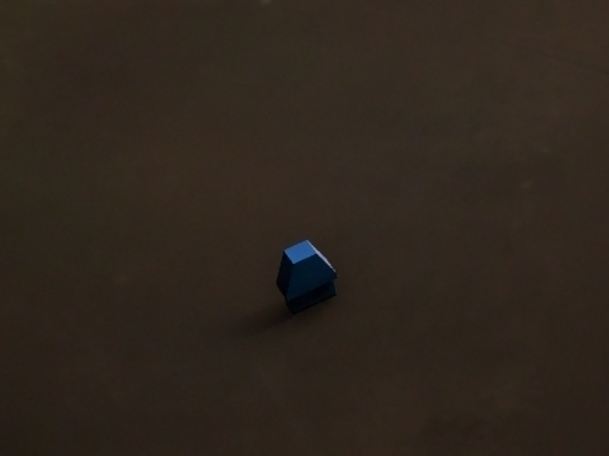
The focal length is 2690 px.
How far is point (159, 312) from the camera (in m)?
1.024
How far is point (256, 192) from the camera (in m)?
1.065
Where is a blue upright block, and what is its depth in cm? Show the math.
Position in the image: (296, 279)
Opposite edges: (278, 287), (329, 263)
Span in the image = √((329 - 278)² + (287 - 263)²) = 56 px
Actual span ≈ 2.1 cm
Depth = focal length × actual span / span in the image = 2690 × 2.1 / 56 = 100.9 cm
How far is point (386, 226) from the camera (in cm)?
103.8
